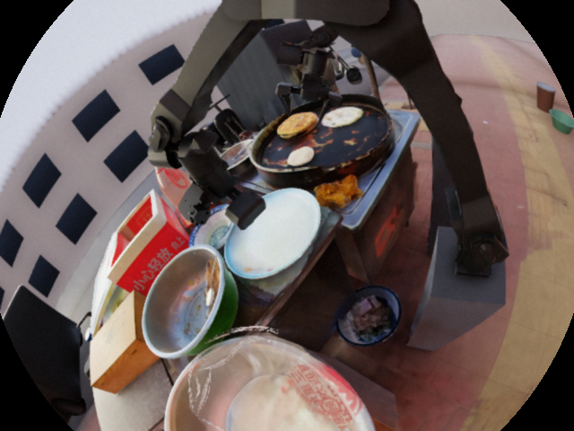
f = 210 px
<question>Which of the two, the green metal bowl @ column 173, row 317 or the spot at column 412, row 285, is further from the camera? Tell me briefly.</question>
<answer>Farther: the spot at column 412, row 285</answer>
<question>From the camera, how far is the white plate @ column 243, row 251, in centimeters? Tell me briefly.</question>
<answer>Roughly 50.7 cm from the viewpoint.</answer>
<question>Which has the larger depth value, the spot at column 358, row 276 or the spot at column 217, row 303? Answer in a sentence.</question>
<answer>The spot at column 358, row 276 is farther.</answer>
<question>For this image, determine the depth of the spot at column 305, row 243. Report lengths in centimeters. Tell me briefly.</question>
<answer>Maybe 43.2 cm.</answer>
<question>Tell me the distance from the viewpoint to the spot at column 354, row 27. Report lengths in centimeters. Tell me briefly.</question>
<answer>Somewhere near 8.6 cm.</answer>
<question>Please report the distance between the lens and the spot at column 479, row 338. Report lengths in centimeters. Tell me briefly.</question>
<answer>Roughly 52.7 cm from the viewpoint.</answer>
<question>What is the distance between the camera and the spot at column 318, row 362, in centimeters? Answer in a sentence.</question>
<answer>The depth is 22.7 cm.</answer>
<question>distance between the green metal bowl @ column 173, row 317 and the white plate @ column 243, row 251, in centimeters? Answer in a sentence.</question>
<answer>That's roughly 25.9 cm.</answer>
